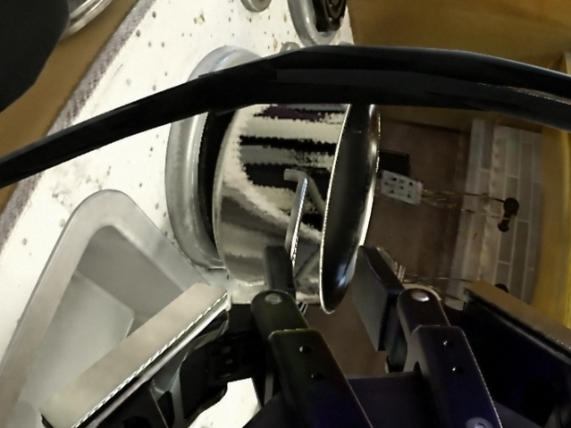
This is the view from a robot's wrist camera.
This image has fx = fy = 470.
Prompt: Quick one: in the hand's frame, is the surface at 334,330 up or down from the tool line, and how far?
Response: 19.9 cm down

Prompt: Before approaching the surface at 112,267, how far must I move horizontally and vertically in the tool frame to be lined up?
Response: 9.7 cm left; 3.7 cm down

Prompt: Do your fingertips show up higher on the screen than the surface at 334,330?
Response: yes

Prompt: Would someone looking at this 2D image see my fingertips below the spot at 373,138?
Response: yes

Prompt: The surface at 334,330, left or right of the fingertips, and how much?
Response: 8.0 cm right

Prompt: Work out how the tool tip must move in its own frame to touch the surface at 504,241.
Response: 25.9 cm right; 9.1 cm down; 26.1 cm forward

